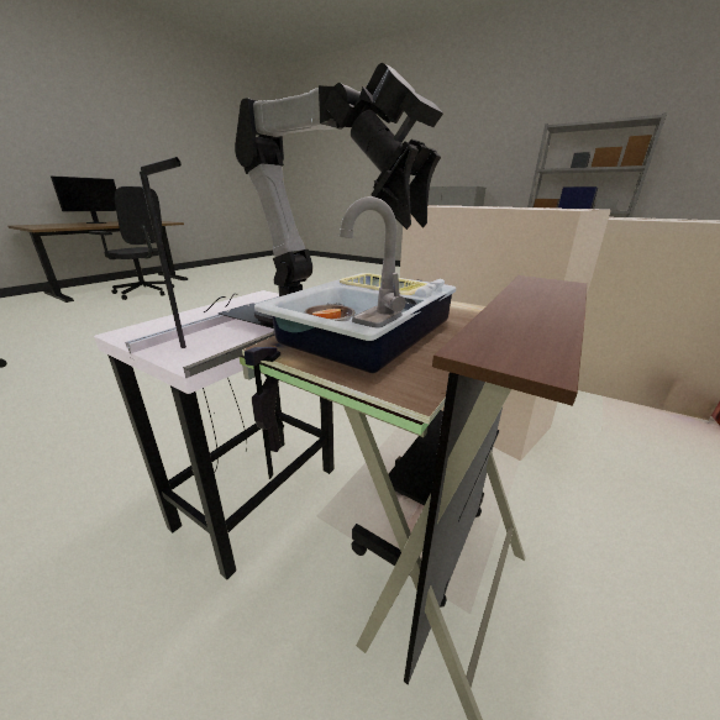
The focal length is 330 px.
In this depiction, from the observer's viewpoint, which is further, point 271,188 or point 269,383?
point 271,188

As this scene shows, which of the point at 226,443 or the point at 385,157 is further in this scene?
the point at 226,443

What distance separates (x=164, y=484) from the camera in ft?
3.42

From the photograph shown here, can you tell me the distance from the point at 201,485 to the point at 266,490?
0.27 m

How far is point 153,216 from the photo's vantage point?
2.090 ft

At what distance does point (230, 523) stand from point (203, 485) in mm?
198

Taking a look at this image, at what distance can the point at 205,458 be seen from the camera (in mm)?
800

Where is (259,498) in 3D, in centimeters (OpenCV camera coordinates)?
(-31.0, 42.8, 102.8)

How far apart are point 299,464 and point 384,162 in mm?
965

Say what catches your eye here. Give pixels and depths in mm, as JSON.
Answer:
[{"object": "toy sink", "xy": [372, 326], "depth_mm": 522}]

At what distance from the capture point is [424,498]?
2.625 feet

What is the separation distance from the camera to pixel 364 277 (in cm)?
86.1

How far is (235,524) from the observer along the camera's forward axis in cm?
96.1

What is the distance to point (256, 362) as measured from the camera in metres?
0.55

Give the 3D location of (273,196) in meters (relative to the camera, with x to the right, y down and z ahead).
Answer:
(-0.198, -0.373, 0.752)

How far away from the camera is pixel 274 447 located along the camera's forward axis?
663 millimetres

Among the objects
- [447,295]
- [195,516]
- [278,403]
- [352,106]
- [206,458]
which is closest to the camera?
[352,106]

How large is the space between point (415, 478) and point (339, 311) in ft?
1.60
